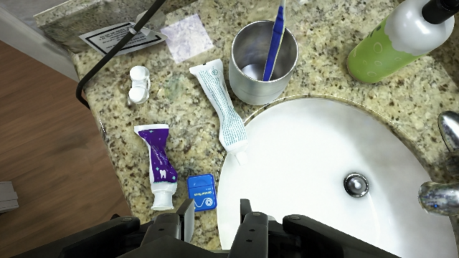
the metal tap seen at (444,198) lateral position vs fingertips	262mm to the right
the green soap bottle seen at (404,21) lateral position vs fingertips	204mm to the right
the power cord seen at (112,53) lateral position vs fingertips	159mm to the left
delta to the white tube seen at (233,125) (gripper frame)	14mm to the right, 72mm up, 164mm forward
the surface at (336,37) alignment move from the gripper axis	189mm to the right, 224mm up
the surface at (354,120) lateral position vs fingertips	248mm to the right
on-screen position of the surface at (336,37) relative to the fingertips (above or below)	above
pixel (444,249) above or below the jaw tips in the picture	below
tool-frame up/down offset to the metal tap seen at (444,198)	17mm down
